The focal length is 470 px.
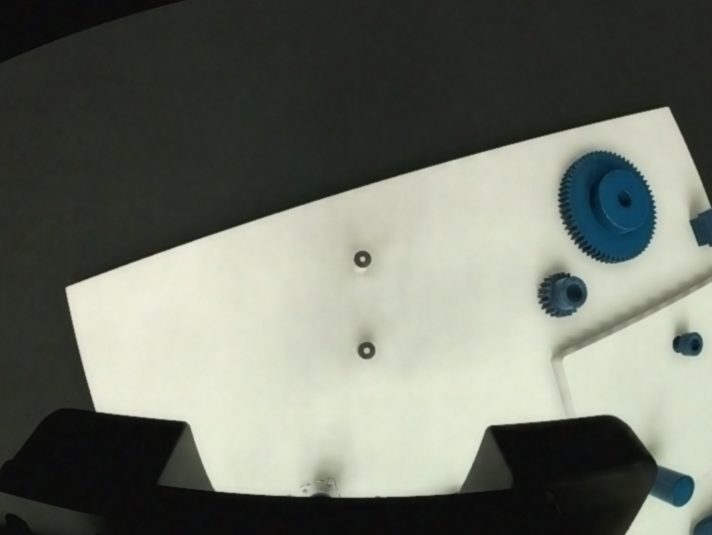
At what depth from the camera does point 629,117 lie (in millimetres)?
245

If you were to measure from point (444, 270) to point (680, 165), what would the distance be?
178 mm

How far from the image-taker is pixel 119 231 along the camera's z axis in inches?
8.98

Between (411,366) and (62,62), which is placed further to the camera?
(62,62)

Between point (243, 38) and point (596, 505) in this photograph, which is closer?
point (596, 505)

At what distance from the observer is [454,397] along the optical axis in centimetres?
21.7

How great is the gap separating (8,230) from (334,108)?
209mm

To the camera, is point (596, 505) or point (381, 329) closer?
point (596, 505)

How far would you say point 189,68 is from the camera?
24.5 centimetres

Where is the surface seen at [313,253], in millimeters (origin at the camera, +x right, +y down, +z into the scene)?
(-20, -7, 224)

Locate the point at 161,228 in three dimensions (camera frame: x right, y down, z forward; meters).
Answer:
(-0.102, -0.021, 0.229)

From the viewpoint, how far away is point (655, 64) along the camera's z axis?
262 millimetres

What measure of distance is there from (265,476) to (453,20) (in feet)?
0.92

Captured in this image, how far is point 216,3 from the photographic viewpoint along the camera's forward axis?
0.25 metres

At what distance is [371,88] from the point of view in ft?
0.81

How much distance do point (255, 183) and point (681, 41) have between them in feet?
1.09

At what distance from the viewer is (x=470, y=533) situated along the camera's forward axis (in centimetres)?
3.6
